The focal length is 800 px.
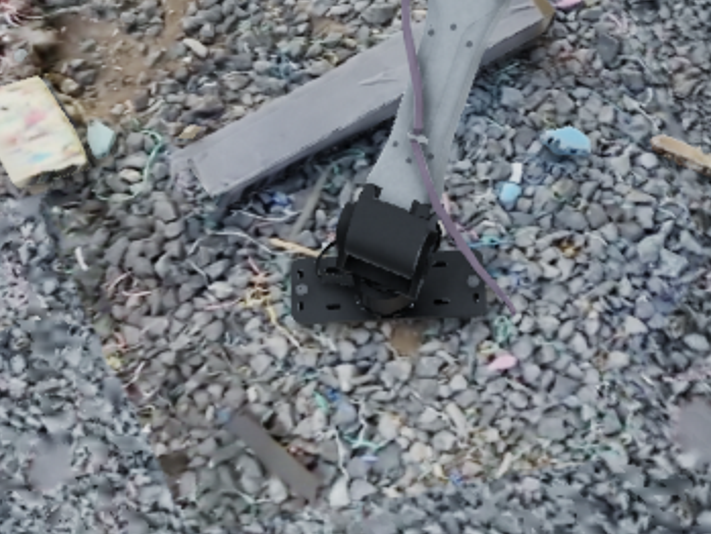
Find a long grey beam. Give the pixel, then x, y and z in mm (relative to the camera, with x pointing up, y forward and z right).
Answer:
[320,115], at (165, 875, -39)

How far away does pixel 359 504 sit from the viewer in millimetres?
781

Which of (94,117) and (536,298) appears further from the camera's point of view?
(94,117)

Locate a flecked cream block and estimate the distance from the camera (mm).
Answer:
[29,119], 923 mm

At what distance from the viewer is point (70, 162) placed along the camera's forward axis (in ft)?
2.955

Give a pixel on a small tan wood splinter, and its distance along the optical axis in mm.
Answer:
[699,164], 848 mm

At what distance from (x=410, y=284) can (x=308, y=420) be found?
0.182m

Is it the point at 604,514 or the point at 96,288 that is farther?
the point at 96,288

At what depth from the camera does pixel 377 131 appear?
90.6cm

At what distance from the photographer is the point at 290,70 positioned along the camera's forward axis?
936mm

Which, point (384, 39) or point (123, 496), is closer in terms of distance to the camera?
point (123, 496)

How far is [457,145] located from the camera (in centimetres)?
88.9

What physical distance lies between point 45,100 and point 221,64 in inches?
8.41

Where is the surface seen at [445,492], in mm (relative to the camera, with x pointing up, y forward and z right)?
(-219, 777, 86)

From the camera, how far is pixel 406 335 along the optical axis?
829 millimetres

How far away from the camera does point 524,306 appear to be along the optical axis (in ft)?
2.713

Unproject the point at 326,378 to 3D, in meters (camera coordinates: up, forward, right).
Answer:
(-0.115, 0.821, -0.030)

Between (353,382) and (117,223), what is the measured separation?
1.084 feet

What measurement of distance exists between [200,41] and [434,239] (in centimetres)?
43.2

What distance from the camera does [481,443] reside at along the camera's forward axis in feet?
2.587
